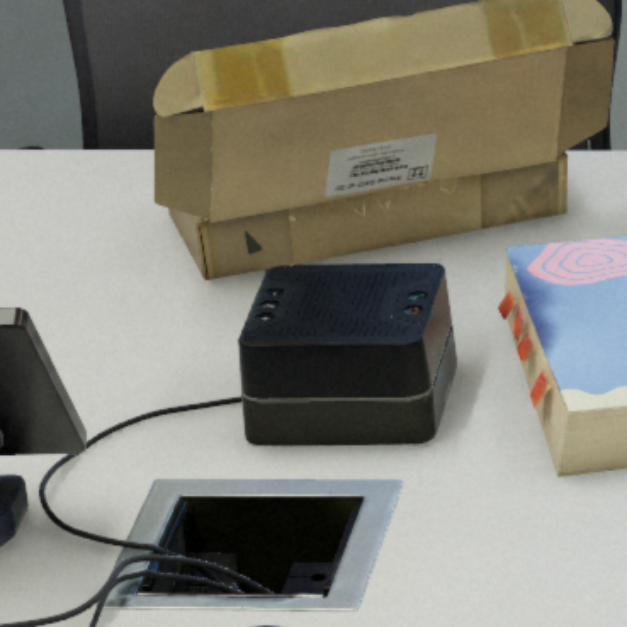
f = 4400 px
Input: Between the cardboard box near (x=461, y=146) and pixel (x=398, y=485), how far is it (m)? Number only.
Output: 0.35
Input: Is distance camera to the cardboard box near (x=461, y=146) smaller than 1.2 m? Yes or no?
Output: no
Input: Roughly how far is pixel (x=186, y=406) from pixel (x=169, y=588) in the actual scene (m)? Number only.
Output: 0.17
